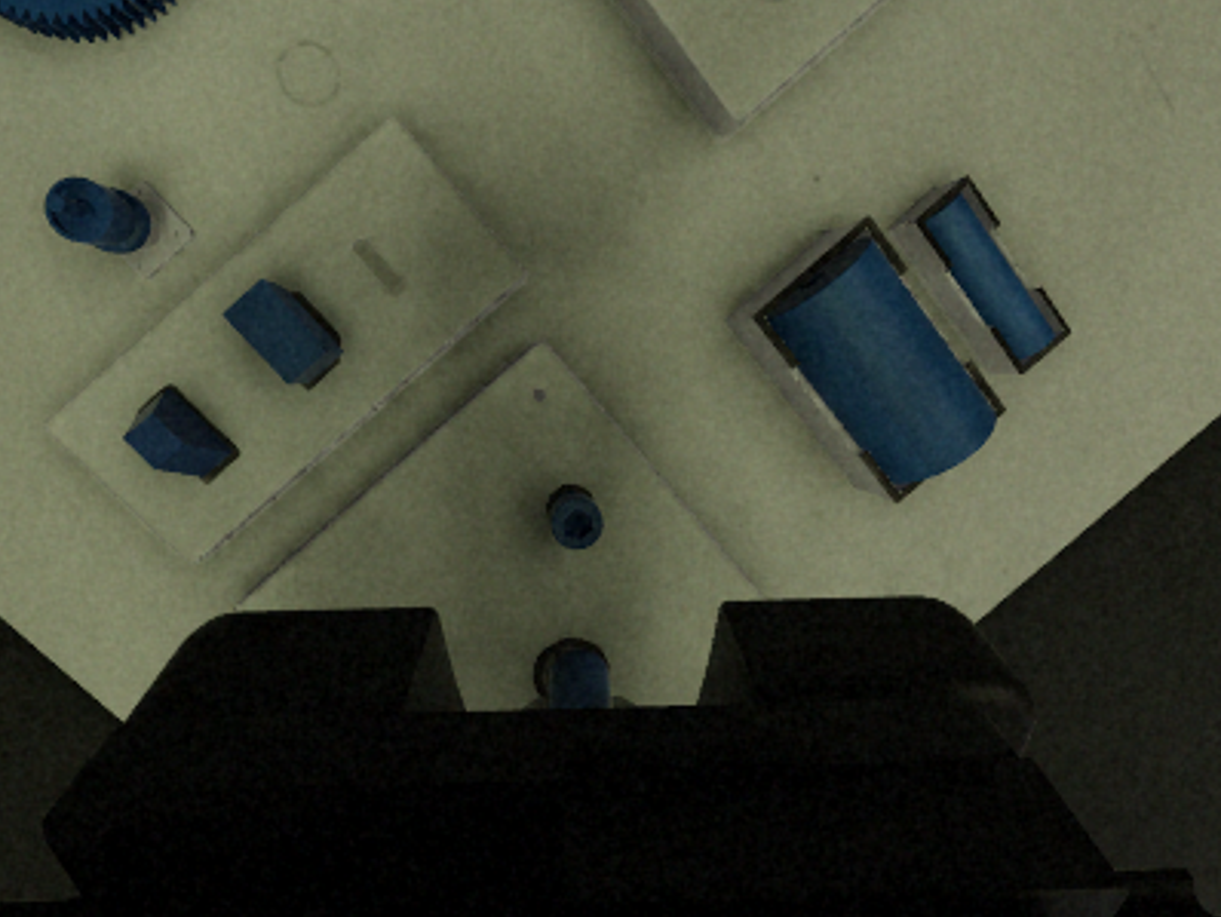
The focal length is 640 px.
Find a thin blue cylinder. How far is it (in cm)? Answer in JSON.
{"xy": [955, 231], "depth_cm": 17.0}
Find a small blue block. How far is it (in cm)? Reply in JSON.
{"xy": [167, 433], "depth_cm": 14.6}
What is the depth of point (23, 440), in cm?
16.6
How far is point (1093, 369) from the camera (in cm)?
19.6
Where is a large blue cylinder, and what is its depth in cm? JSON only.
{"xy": [931, 406], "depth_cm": 15.6}
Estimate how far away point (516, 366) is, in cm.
16.8
